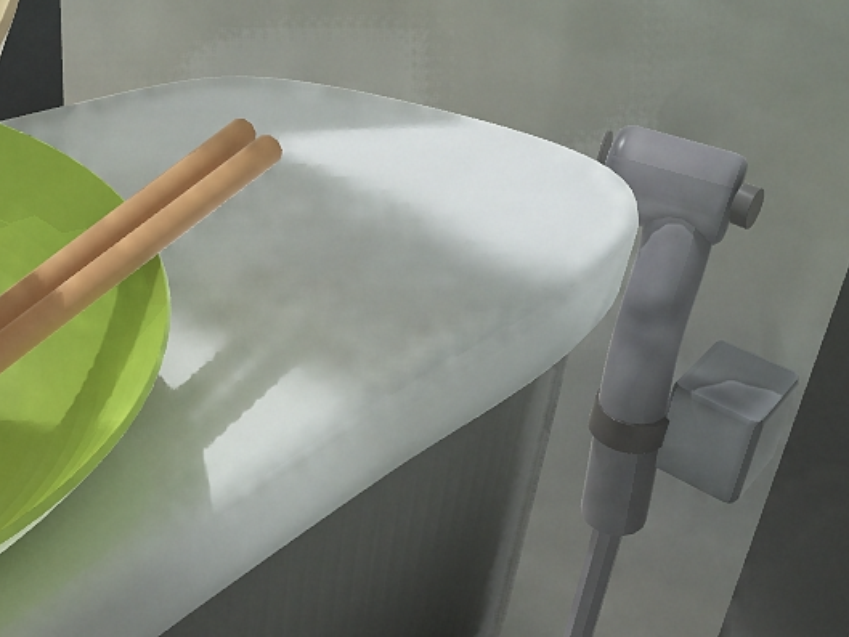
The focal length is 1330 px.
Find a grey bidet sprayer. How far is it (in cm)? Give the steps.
Pixel: (724, 421)
Edges: (602, 381), (794, 394)
Apparent size = sqrt((794 - 602)**2 + (394 - 381)**2) = 192 px
True size ~ 8.1 cm
Distance from the camera = focal length * true size / apparent size = 1330 * 8.1 / 192 = 56.1 cm
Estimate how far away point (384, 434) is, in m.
0.302
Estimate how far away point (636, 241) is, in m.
0.621
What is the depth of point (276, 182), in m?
0.387
